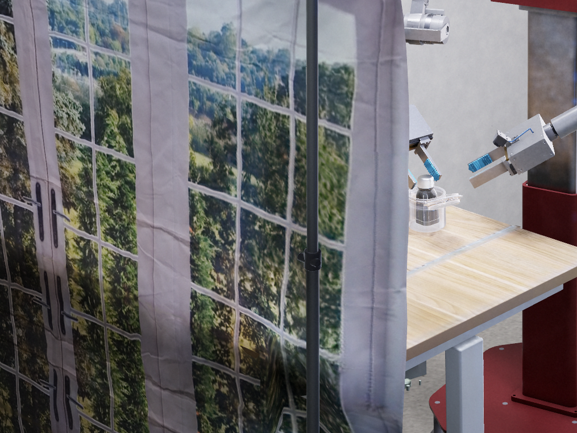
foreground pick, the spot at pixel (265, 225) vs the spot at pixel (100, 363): The spot at pixel (265, 225).
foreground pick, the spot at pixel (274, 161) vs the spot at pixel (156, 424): The spot at pixel (274, 161).
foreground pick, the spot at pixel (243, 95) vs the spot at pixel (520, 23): The spot at pixel (243, 95).
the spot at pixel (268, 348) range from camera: 3.15 meters.
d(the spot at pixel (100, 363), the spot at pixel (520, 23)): 2.35 meters.
